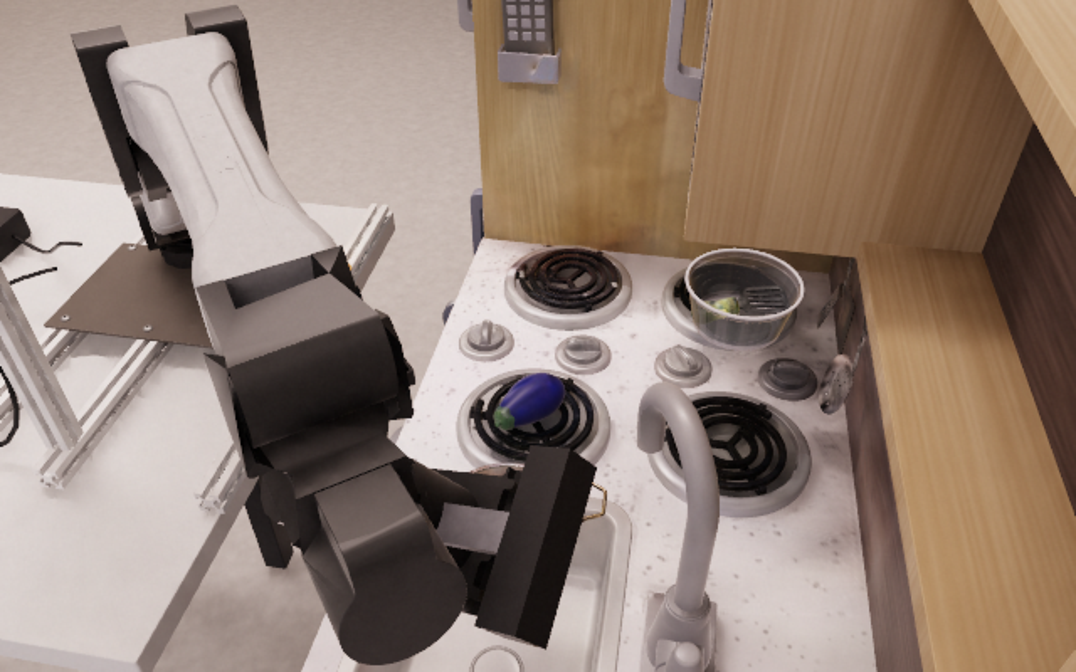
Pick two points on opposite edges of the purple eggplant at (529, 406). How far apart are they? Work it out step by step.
Physical size: about 3.8 cm
Edge pixels: (517, 381), (537, 421)
Apparent size = sqrt((537 - 517)^2 + (421 - 381)^2) = 45 px
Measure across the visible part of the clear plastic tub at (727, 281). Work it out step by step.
Physical size: about 10.2 cm
Edge pixels: (691, 299), (801, 299)
Apparent size = 801 - 691 = 110 px
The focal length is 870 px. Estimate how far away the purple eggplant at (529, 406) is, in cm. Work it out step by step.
Depth = focal length * physical size / apparent size = 870 * 3.8 / 45 = 73.5 cm
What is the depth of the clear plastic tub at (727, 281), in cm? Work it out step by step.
Depth = focal length * physical size / apparent size = 870 * 10.2 / 110 = 80.7 cm
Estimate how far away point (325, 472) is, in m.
0.373
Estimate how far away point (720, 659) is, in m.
0.594
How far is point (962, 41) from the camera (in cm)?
41.0
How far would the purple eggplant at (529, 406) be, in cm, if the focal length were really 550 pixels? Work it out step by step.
Depth = focal length * physical size / apparent size = 550 * 3.8 / 45 = 46.4 cm
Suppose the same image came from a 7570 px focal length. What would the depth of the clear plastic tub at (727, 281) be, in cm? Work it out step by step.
Depth = focal length * physical size / apparent size = 7570 * 10.2 / 110 = 701.9 cm
